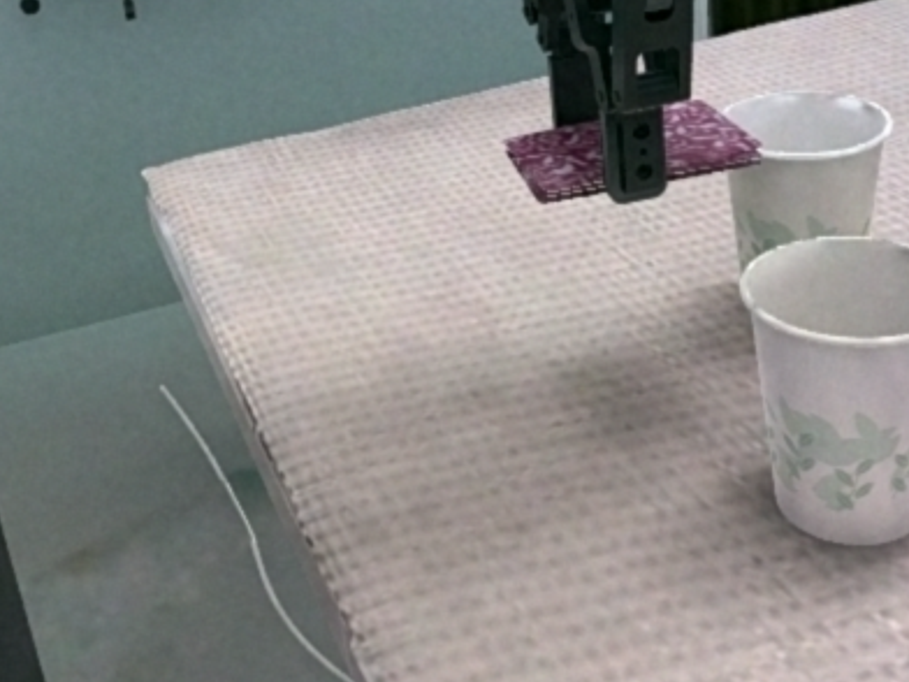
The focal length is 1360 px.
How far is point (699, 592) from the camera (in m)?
0.459
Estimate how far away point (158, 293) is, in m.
2.168
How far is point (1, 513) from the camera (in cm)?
168.3
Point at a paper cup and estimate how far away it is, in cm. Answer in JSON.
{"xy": [873, 407], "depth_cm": 43.8}
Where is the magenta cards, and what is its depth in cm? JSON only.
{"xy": [583, 154], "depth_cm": 53.2}
